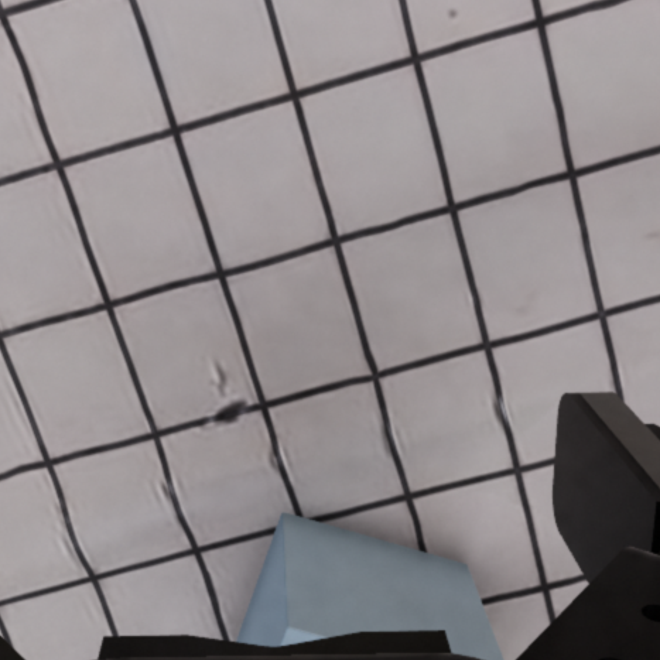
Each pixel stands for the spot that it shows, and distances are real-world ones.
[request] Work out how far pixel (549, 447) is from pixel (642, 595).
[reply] around 26.6 centimeters
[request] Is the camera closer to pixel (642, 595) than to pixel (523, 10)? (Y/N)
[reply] Y
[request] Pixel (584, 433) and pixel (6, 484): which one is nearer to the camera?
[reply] pixel (584, 433)
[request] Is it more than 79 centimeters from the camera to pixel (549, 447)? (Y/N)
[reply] N
